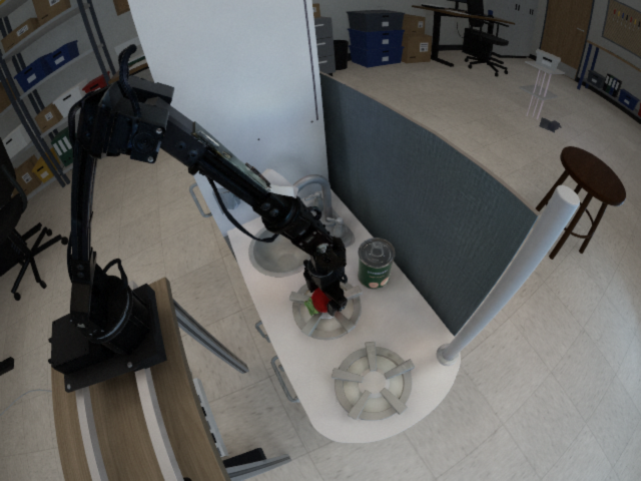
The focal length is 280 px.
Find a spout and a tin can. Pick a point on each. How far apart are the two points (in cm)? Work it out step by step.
Spout: at (327, 208), depth ≈ 61.6 cm
Tin can: at (373, 271), depth ≈ 50.3 cm
Gap in the image plane ≈ 14.7 cm
Depth gap = 61.6 - 50.3 = 11.3 cm
Distance = √(gap in the image plane² + depth gap²) = √(14.7² + 11.3²) = 18.5 cm
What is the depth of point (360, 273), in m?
0.543
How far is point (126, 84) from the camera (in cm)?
12.6
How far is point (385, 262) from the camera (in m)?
0.501
